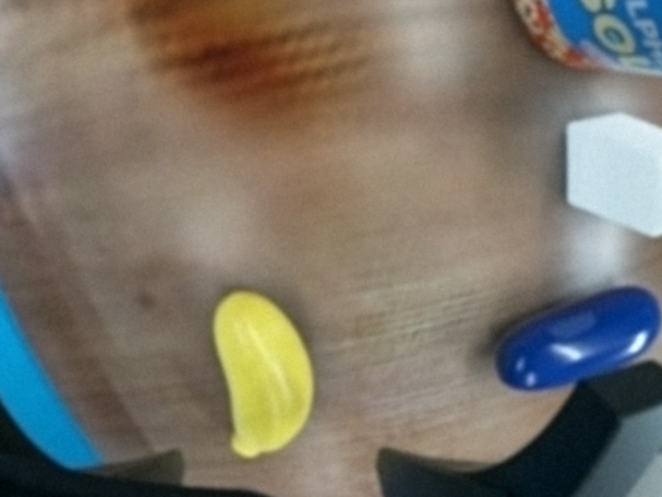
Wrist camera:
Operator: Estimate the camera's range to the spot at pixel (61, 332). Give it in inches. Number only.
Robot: 6.5
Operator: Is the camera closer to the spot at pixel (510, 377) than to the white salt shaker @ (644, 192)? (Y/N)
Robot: N.
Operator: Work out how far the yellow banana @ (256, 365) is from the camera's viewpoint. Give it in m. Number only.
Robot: 0.146
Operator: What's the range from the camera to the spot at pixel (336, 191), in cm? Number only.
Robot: 15.6
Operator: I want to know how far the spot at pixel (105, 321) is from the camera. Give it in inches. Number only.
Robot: 6.5
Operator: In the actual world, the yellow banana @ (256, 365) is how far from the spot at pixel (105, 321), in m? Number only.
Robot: 0.076
